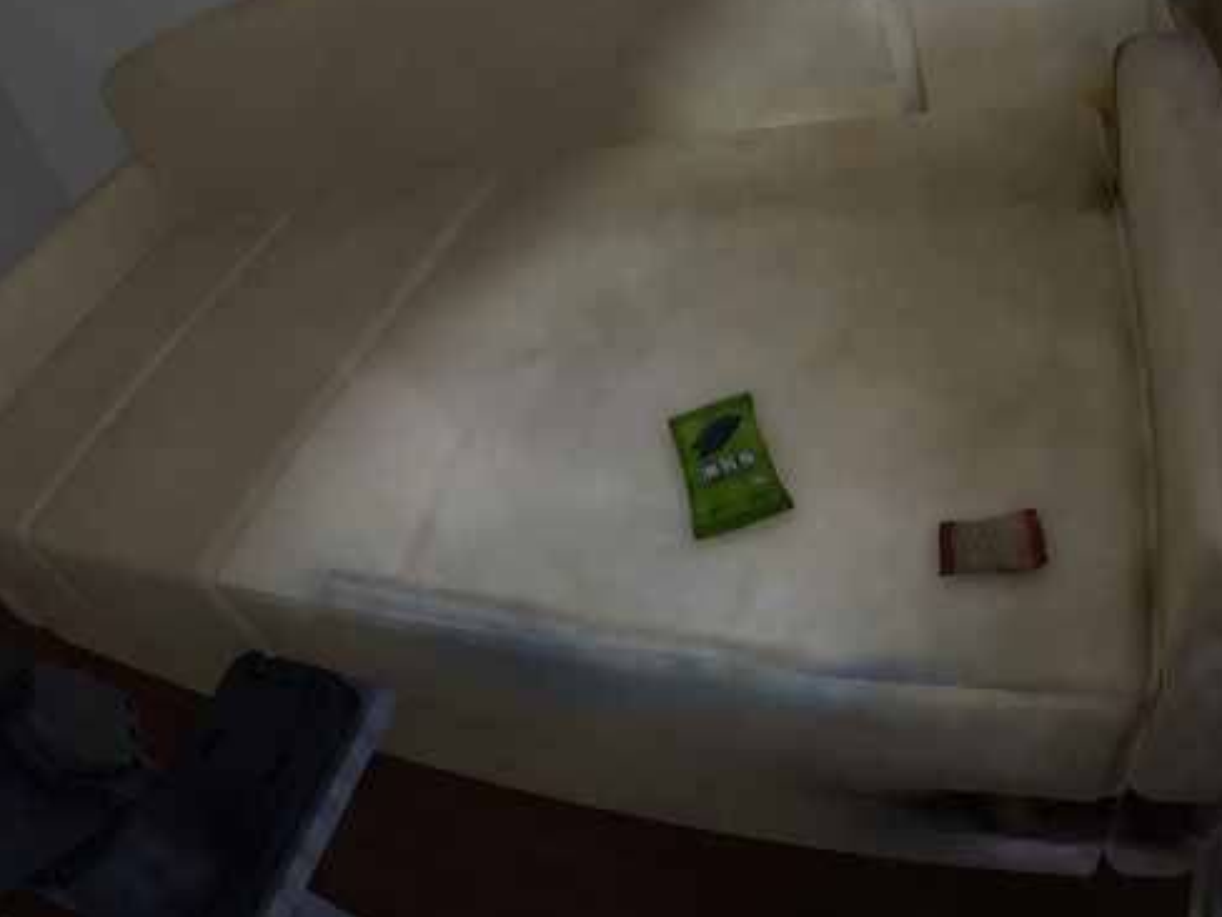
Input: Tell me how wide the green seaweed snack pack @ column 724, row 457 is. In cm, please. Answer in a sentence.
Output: The estimated width of the green seaweed snack pack @ column 724, row 457 is 7.1 centimetres.
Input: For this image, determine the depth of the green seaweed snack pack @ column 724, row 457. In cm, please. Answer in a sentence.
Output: From the viewpoint of this photo, the green seaweed snack pack @ column 724, row 457 is 73.1 centimetres away.
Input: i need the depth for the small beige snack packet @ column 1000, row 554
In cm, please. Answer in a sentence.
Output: Looking through the camera, the small beige snack packet @ column 1000, row 554 is about 58.3 centimetres away.
